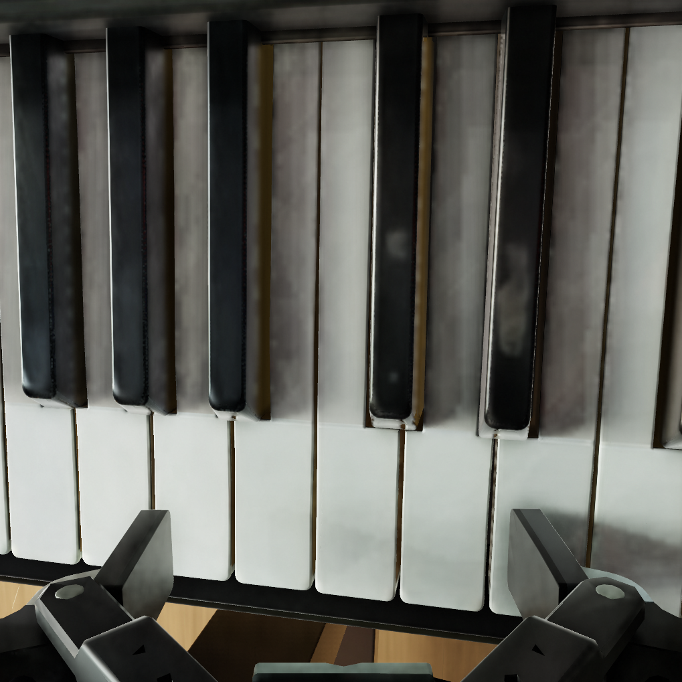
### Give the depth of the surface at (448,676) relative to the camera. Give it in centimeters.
I'd say 101.7 centimeters.

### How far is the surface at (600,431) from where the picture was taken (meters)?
Roughly 0.166 meters from the viewpoint.

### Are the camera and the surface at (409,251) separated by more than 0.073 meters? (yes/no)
yes

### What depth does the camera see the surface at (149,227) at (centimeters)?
About 17.3 centimeters from the camera.

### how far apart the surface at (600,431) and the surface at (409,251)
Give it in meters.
I'd say 0.065 meters.

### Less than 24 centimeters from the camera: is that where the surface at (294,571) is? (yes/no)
yes

